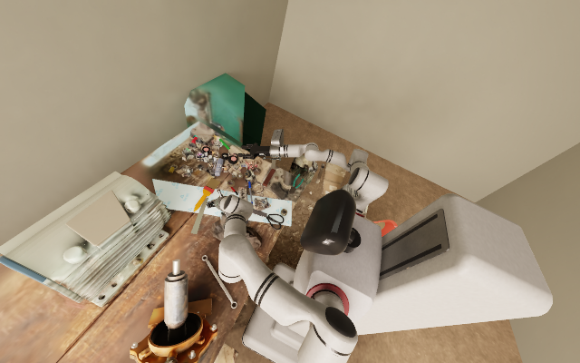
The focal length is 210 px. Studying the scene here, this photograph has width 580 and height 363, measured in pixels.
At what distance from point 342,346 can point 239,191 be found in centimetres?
79.2

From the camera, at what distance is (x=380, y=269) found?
551 mm

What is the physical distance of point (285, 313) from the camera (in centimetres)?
39.6

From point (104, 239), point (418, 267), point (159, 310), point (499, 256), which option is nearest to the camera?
point (499, 256)

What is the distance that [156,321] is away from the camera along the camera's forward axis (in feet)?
2.061

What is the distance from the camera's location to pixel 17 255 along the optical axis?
50.3cm

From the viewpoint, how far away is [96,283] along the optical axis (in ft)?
1.921

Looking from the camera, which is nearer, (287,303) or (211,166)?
(287,303)

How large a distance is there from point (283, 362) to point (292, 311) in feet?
3.376

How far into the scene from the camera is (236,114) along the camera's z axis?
5.008 feet

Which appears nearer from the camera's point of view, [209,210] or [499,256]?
[499,256]

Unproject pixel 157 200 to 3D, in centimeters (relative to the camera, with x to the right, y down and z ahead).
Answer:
(-46.1, 6.4, 71.5)

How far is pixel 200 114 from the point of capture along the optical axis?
142.2 cm

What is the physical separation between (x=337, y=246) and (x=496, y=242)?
0.280 m

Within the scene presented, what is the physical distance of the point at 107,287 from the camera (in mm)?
666

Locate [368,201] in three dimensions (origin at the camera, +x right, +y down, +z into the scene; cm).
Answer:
(25.6, 6.7, 67.4)

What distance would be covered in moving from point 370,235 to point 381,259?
0.071 metres
